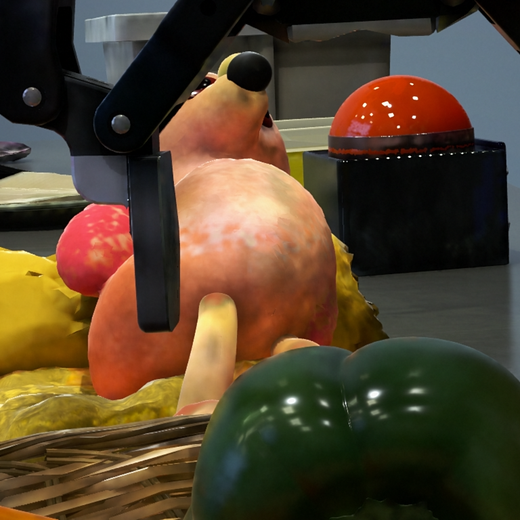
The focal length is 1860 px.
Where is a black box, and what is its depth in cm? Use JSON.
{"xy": [400, 165], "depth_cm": 111.8}
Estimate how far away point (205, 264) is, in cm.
66.0
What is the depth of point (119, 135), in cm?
38.1
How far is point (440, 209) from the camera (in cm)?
112.7
